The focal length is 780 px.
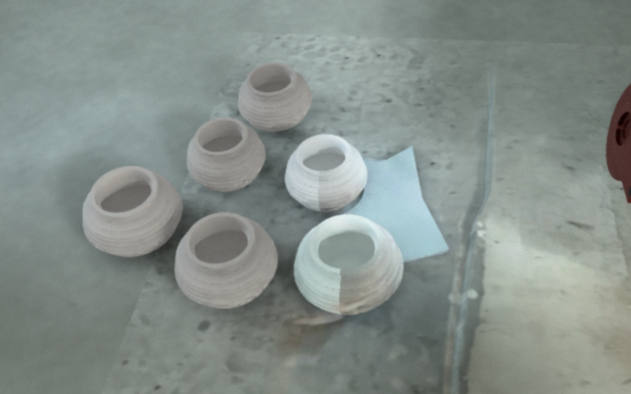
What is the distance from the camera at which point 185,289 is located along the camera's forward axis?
86.6 centimetres

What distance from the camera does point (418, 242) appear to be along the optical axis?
3.026 feet

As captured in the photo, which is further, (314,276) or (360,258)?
(360,258)

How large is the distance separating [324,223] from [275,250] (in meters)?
0.071

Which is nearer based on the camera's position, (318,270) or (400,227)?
(318,270)

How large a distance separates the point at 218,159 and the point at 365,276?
0.851ft

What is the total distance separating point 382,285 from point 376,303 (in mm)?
20

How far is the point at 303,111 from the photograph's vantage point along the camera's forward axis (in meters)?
1.053

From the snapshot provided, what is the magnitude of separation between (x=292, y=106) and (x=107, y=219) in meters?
0.288

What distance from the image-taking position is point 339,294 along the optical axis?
0.823 m

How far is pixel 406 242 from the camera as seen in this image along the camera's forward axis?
3.032 feet

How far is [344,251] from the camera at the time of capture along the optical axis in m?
0.910

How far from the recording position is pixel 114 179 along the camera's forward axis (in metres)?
0.950

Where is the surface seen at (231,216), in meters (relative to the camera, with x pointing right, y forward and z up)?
(-0.094, 0.883, -0.022)

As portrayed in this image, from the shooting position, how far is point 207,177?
97.6 centimetres

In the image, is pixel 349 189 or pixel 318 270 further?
pixel 349 189

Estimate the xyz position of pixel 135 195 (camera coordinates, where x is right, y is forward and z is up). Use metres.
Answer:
(-0.229, 0.993, 0.002)

